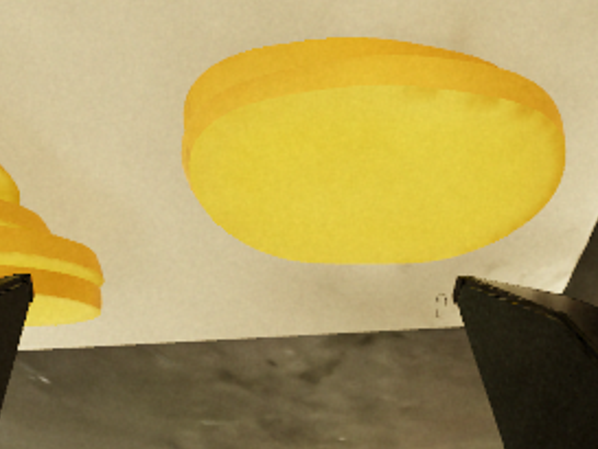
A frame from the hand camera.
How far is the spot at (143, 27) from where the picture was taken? Estimated at 9.2 centimeters.
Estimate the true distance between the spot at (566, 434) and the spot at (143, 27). Roughly 8.9 centimeters.
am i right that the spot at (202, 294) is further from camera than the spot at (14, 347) Yes.
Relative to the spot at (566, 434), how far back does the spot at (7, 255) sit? by 2.8 centimeters
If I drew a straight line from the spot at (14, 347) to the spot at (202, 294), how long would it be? Roughly 7.2 centimeters.
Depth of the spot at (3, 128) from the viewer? It's roughly 10.7 centimeters from the lens.
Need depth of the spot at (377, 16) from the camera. Around 9.4 centimeters.
